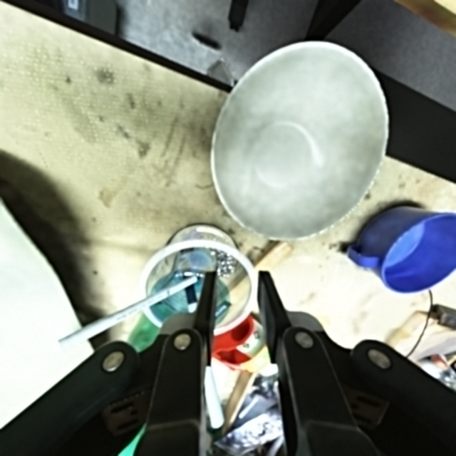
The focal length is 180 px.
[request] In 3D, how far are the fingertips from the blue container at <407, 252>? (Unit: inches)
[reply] Roughly 11.4 inches.
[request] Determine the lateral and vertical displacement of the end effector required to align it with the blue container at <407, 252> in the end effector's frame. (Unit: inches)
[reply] Right by 9.8 inches; down by 2.1 inches.
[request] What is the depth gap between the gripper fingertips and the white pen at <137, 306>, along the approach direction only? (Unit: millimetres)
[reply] Roughly 20 millimetres.
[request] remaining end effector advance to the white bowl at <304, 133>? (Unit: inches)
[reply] Roughly 4.3 inches.
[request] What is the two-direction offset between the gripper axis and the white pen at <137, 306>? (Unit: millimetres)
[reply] Left by 73 millimetres; down by 36 millimetres.
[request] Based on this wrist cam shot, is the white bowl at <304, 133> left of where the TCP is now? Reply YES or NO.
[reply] NO.
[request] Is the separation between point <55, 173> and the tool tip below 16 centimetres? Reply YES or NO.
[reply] NO.
